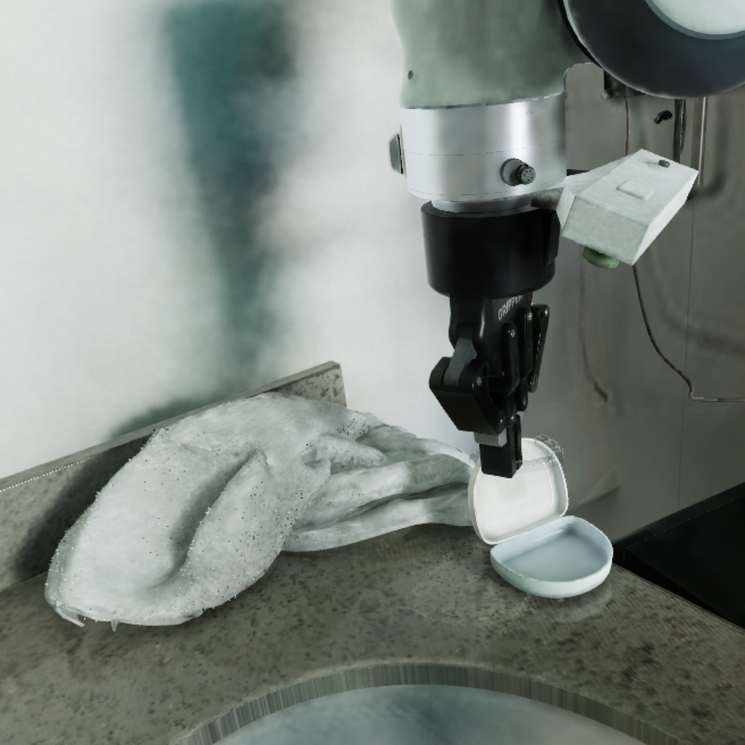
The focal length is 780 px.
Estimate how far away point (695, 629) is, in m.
0.481
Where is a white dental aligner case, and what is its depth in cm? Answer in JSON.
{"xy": [562, 549], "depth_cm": 56.4}
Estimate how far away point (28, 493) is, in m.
0.568
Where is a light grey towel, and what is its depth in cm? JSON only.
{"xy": [291, 454], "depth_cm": 55.2}
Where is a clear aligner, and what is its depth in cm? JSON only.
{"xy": [553, 446], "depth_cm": 51.7}
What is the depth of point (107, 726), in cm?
44.5
